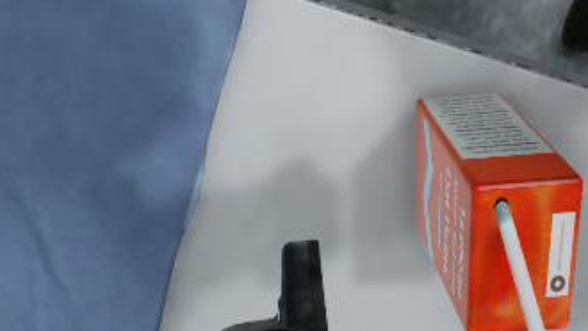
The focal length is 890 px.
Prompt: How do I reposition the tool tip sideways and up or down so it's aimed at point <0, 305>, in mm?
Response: 148 left, then 90 down

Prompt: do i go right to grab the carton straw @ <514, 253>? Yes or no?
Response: Yes

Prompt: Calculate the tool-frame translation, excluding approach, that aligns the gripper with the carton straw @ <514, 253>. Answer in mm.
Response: 28 right, then 27 down

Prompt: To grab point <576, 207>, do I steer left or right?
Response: right

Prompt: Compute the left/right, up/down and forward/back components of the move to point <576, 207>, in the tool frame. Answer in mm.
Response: 47 right, then 18 down, then 81 forward

